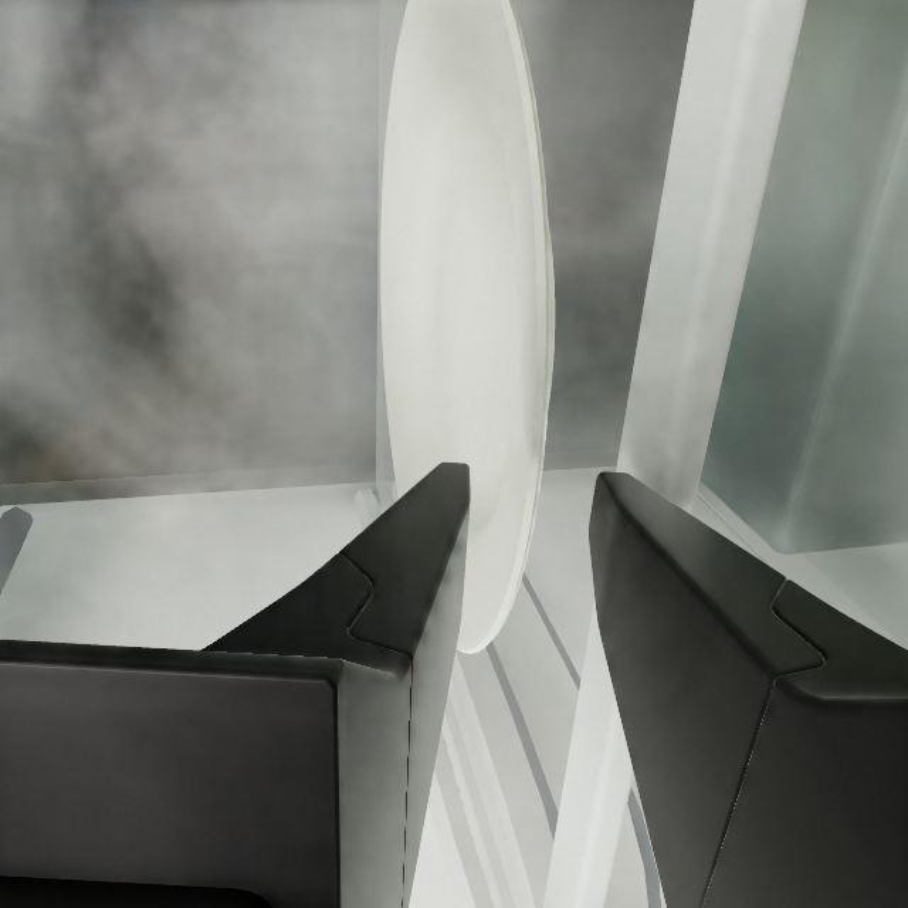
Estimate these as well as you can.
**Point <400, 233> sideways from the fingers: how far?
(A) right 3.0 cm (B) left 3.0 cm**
B

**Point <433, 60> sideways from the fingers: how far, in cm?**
left 1.8 cm

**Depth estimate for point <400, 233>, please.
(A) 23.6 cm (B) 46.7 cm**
A

